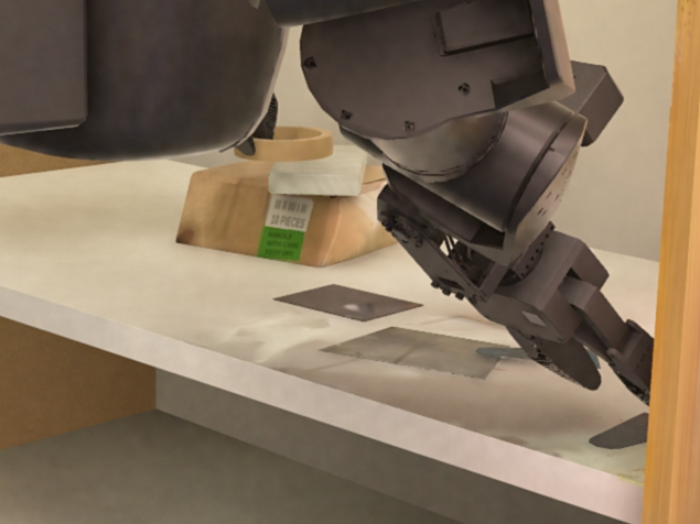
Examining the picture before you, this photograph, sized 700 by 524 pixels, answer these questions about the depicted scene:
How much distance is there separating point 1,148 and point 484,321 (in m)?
0.855

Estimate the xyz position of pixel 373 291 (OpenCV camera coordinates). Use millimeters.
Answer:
(22, 27, 1556)

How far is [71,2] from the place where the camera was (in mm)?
991

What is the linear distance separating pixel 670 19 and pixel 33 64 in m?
0.853

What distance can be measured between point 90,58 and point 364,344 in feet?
1.448

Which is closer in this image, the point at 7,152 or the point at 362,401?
the point at 362,401

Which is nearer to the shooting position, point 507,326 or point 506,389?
point 507,326

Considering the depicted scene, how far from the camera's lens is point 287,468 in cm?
211.8

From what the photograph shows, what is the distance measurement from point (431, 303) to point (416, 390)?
0.267 m

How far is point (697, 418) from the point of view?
3.410ft

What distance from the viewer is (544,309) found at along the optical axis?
1.031 meters

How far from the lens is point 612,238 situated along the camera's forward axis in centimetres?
174.3

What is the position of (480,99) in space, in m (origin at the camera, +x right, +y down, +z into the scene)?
(0.057, -0.071, 0.722)

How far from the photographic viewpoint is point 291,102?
6.743 feet

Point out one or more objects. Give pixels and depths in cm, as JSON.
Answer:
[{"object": "dark rectangular sheet", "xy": [346, 297], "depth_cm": 152.3}, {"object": "dark flat blade", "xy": [636, 434], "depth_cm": 116.6}, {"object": "grey flat sheet", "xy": [418, 345], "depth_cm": 137.5}]

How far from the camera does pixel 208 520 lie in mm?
1942

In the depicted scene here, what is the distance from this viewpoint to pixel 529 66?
719 mm

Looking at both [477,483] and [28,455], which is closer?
[477,483]
